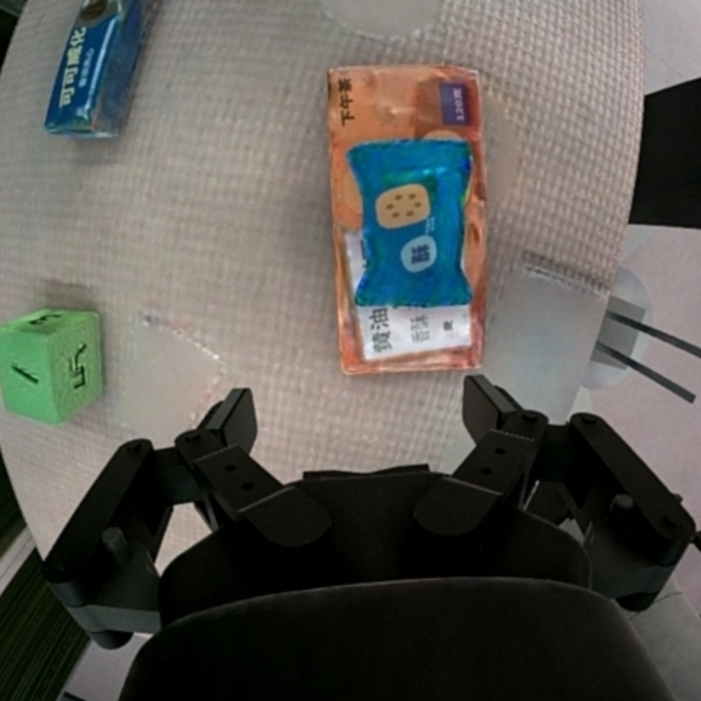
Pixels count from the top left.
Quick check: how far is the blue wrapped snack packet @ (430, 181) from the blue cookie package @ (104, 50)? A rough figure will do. about 26 cm
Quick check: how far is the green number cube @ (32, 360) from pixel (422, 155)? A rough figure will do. about 30 cm
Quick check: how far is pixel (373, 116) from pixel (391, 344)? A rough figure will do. about 15 cm
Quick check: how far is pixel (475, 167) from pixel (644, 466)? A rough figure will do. about 20 cm
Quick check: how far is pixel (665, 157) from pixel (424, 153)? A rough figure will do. about 34 cm
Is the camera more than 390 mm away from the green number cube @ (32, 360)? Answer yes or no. no
